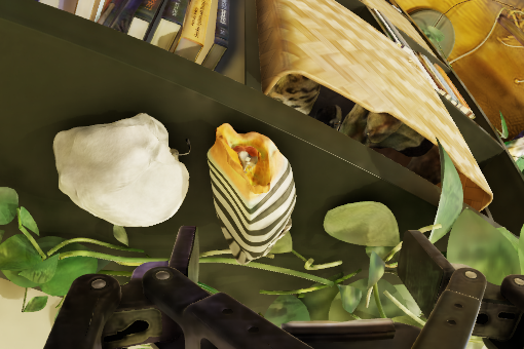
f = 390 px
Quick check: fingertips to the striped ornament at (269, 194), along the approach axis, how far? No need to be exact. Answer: 0.09 metres.
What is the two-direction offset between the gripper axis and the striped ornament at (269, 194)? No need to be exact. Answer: Left: 0.01 metres, then down: 0.01 metres.
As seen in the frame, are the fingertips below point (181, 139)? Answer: Yes.
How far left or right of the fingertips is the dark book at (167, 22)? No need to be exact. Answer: Left: 0.10 metres.
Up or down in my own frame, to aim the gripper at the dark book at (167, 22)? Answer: Up.
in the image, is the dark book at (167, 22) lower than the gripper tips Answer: No.
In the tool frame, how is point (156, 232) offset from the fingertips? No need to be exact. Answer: Left: 0.11 metres, then down: 0.08 metres, then forward: 0.18 metres.
